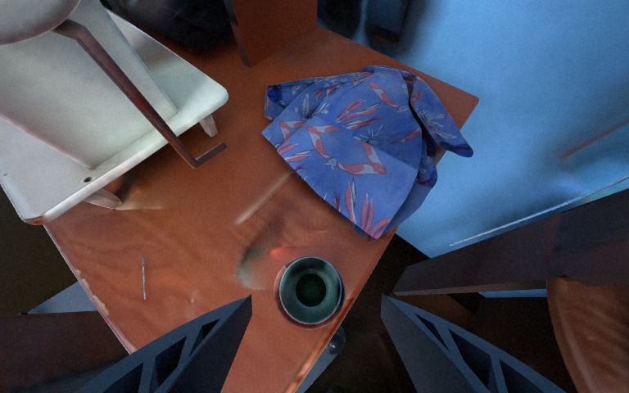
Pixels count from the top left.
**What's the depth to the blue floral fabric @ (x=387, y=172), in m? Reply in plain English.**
About 0.22 m from the camera.

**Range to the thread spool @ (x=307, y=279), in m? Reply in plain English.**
0.08 m.

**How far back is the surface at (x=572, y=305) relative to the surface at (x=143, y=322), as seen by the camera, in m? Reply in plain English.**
I'd say 0.06 m.

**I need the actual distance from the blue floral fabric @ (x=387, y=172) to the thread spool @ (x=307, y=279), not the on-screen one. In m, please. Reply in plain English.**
Approximately 0.16 m.

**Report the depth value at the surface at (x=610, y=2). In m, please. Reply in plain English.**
The depth is 0.23 m.

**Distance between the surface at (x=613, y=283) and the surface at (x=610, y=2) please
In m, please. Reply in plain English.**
~0.30 m

